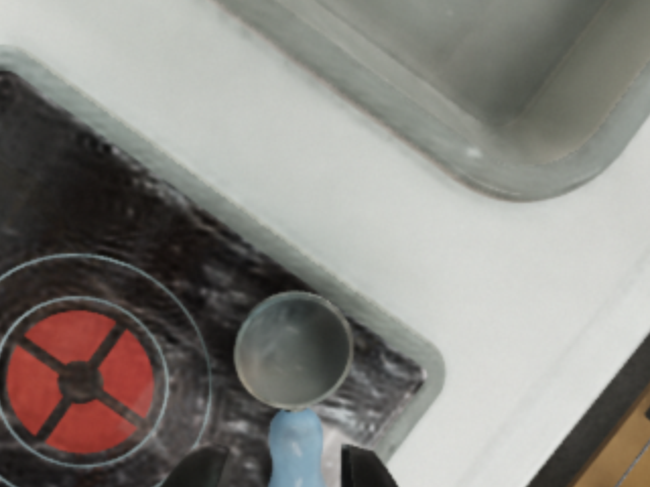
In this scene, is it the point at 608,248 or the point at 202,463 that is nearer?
the point at 202,463

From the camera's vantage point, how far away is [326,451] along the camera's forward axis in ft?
0.69

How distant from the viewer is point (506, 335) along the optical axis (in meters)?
0.21

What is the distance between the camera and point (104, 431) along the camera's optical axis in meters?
0.21

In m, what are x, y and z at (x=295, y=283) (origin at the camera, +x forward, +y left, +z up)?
(0.201, 0.010, -0.013)

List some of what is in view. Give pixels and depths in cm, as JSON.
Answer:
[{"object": "scoop", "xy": [295, 364], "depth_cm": 20.1}]

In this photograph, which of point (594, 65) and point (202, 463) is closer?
point (202, 463)

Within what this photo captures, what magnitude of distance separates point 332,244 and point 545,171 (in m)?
0.07

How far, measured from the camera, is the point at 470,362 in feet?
0.69

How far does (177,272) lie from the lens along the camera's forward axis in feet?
0.66

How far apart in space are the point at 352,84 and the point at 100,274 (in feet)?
0.35

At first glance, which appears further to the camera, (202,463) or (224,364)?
(224,364)

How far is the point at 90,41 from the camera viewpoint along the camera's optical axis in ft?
0.63

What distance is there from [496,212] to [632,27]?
0.294 ft

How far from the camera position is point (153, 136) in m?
0.20

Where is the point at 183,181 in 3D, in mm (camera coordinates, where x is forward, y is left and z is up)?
(195, 48, 21)

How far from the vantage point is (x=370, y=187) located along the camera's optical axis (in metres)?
0.20

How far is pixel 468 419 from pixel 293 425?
2.60 inches
